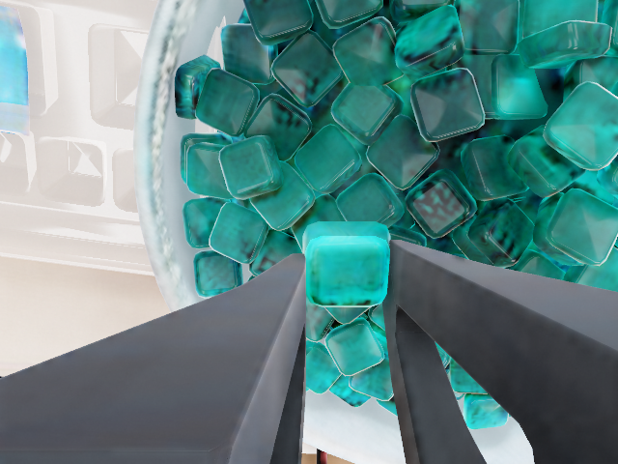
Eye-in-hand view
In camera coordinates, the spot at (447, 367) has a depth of 17.6cm.
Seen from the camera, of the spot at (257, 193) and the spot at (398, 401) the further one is the spot at (257, 193).
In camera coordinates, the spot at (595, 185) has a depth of 13.8cm.
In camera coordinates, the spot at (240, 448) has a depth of 2.7cm.
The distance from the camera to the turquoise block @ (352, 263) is 9.1cm.
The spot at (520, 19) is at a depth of 13.0cm.
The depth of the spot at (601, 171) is 12.2cm.
